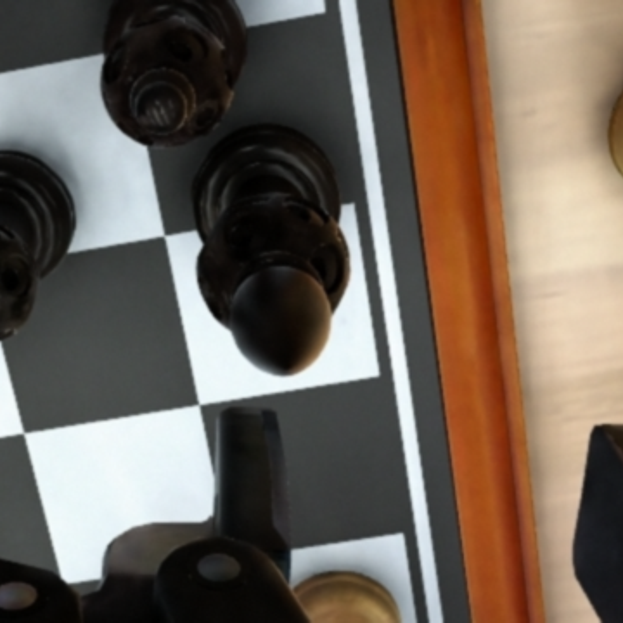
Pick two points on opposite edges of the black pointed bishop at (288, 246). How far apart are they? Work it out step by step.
Real size ≈ 2.5 cm
Edge pixels: (197, 261), (344, 238)
Size in pixels = √((344 - 197)² + (261 - 238)²) = 149 px
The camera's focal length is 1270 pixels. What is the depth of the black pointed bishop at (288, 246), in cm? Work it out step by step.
Depth = focal length · real size / size in pixels = 1270 · 2.5 / 149 = 21.3 cm
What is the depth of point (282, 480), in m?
0.140
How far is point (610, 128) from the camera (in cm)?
27.4
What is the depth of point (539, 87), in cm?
27.4
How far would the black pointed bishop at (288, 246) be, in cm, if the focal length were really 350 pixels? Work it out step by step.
Depth = focal length · real size / size in pixels = 350 · 2.5 / 149 = 5.9 cm
